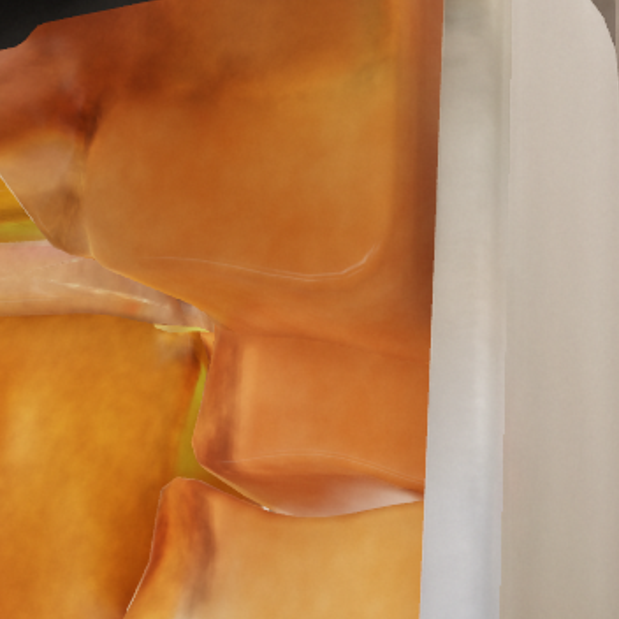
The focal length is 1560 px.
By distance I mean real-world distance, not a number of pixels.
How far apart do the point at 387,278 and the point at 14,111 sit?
87 millimetres

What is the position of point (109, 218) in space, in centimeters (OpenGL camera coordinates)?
(-3.6, 1.6, -28.1)

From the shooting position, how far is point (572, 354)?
0.290 m

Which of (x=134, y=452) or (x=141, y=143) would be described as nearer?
(x=141, y=143)

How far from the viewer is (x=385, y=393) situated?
28.9 cm

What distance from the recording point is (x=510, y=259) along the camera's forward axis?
26.9cm

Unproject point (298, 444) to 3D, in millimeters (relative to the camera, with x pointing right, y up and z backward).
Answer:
(-2, -25, -296)

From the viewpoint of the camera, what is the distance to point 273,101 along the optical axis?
0.264m

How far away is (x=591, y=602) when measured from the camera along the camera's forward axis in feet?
0.931

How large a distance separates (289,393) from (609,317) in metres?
0.066

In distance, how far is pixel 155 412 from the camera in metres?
0.328

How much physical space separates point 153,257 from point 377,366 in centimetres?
4.9

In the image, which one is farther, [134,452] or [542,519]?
[134,452]

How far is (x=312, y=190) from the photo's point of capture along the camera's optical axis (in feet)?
0.836

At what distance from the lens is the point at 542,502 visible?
0.269 meters

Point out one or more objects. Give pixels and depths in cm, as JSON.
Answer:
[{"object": "white plastic tub", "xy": [512, 308], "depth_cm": 26.7}]

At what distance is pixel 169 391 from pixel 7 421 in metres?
0.037
